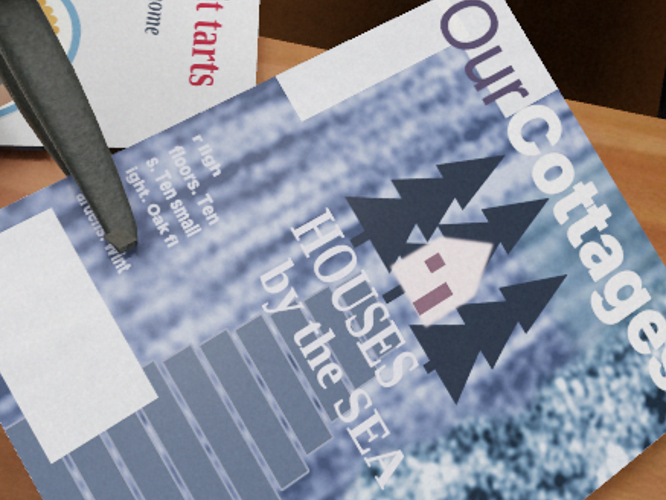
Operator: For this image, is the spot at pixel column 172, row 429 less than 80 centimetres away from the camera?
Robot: Yes
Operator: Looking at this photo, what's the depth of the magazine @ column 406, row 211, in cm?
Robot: 40.1 centimetres
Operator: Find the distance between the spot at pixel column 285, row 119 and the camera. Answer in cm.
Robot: 39.3 centimetres
